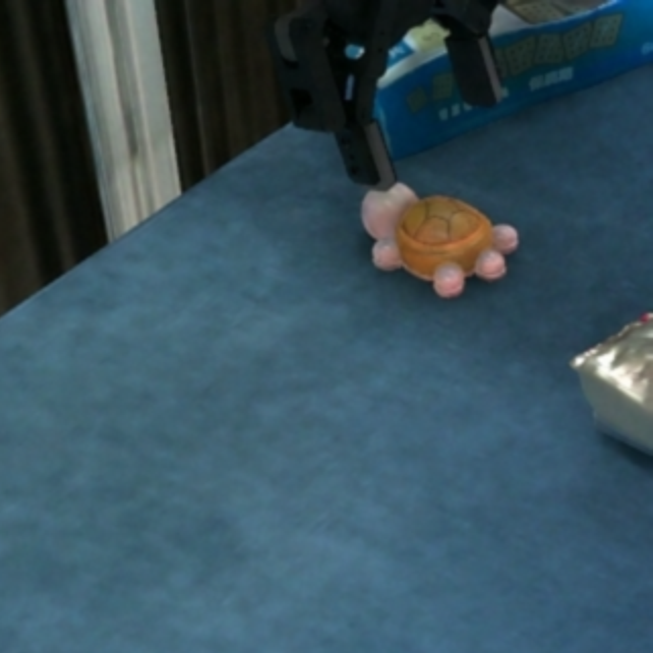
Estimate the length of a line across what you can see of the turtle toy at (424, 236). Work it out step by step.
Real size ≈ 8.2 cm
Opposite edges: (362, 208), (504, 272)
Apparent size = sqrt((504 - 362)^2 + (272 - 208)^2) = 156 px
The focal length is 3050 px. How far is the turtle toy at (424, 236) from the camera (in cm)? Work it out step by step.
Depth = focal length * real size / apparent size = 3050 * 8.2 / 156 = 160.3 cm
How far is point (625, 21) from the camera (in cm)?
163.3
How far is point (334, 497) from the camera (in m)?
1.42
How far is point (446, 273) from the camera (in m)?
1.52
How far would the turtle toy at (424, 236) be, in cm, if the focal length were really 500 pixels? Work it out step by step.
Depth = focal length * real size / apparent size = 500 * 8.2 / 156 = 26.3 cm
